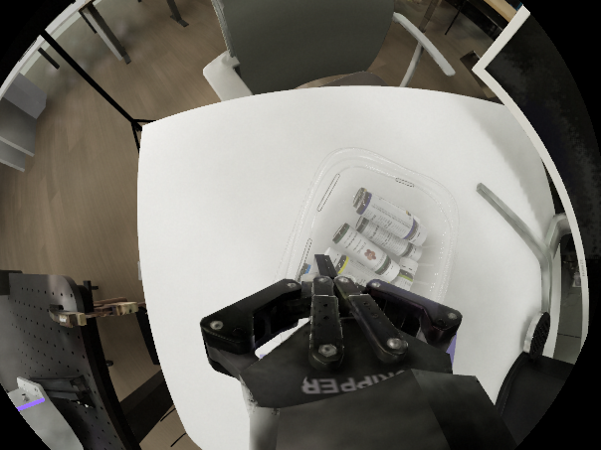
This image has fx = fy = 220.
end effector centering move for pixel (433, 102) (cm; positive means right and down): +21, -19
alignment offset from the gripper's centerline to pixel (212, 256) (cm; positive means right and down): -11, +2
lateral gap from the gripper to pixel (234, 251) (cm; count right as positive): -8
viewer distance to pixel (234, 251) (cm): 24
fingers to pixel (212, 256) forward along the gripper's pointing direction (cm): 6
